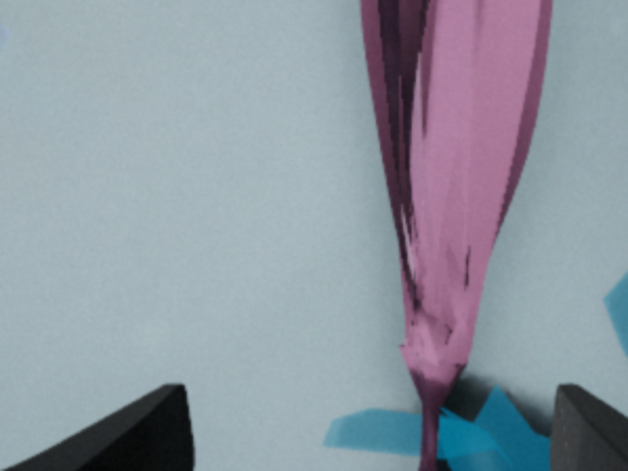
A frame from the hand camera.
> depth from camera for the point at 435,190
In inches, please.
About 6.6in from the camera.
> Is the pink tassel seen at 448,154 farther from the camera than the blue fringed sheet seen at 500,427? True or false?
false
> For the point at 467,108 and the point at 553,455, whose distance to the camera is larger?
The point at 467,108 is the more distant one.
> How far back from the lens is the point at 500,26, in inches?
The point at 500,26 sits about 5.9in away.
> Tell me if the point at 490,78 is beyond 4in from the camera. True or false?
true
